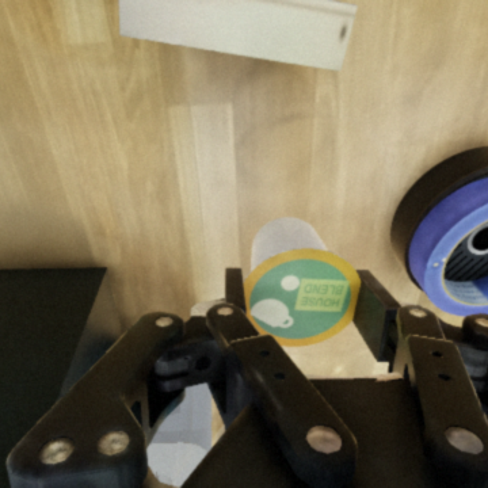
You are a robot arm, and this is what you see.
The drip tray seen at (446, 178) — left of the gripper or not? True or false?
false
find the forward offset of the drip tray seen at (446, 178) from the fingertips along the tool axis
9.9 centimeters
